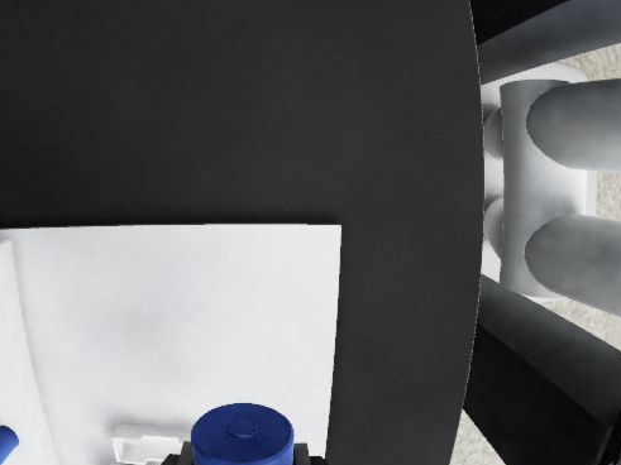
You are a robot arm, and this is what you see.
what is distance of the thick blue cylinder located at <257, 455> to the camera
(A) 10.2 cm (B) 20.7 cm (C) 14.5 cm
(A)

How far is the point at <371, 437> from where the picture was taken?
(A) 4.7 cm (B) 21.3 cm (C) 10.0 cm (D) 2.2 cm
(B)

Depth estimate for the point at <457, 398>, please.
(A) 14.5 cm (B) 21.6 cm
(B)

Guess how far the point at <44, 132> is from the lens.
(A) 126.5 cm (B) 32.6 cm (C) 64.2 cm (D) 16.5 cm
(D)

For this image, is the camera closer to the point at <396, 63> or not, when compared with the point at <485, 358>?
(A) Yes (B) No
(A)

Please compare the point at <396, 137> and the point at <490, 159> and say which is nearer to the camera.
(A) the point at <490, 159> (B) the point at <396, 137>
(B)

